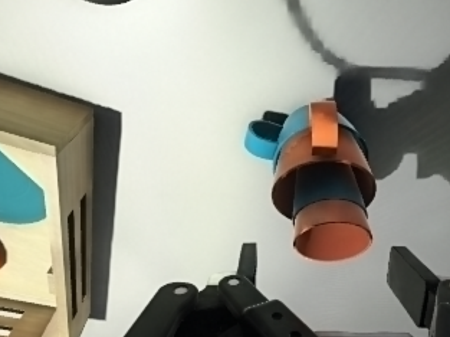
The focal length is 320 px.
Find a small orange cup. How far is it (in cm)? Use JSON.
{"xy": [329, 219], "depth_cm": 15.3}
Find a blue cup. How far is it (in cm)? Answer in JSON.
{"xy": [272, 144], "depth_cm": 18.9}
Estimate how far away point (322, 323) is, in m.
0.396
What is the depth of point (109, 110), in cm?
21.8
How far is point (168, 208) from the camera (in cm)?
27.5
